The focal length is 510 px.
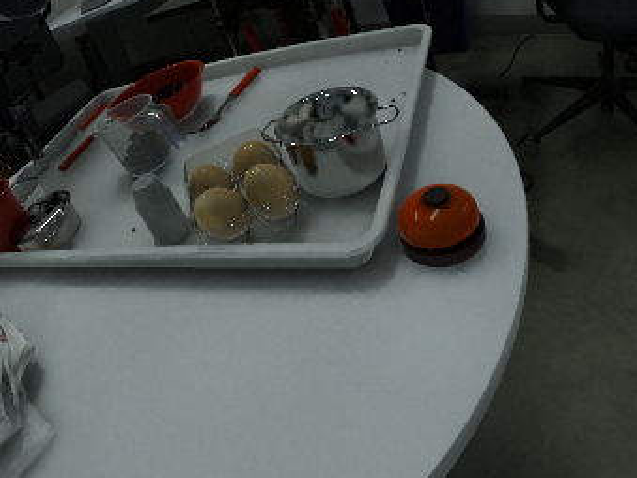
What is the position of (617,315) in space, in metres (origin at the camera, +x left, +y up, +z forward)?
(-0.705, -0.175, 1.057)

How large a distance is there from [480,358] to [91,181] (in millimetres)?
591

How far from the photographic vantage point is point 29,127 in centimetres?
68.4

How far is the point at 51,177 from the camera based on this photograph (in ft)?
2.48

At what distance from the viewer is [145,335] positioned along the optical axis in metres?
0.43

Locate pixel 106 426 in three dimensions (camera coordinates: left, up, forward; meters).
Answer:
(0.170, -0.147, 0.366)

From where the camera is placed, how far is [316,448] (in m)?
0.31

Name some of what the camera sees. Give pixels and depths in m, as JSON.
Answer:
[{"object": "orange domed container", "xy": [440, 219], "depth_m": 0.370}, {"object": "clear measuring cup", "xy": [134, 147], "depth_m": 0.598}, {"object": "white folded towel", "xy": [2, 422], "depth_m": 0.348}]

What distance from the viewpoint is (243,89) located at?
0.73 m

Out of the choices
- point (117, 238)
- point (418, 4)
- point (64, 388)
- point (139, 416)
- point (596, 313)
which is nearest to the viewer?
point (139, 416)

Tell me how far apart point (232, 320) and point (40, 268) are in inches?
12.62

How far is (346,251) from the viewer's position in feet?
1.25

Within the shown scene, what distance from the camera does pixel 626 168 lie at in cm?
138.3

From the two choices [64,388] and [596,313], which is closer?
[64,388]

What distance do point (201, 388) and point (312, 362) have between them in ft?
0.29

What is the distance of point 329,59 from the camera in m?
0.73

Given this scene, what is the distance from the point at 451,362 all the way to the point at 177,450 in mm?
201

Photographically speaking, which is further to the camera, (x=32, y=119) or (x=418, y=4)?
(x=418, y=4)
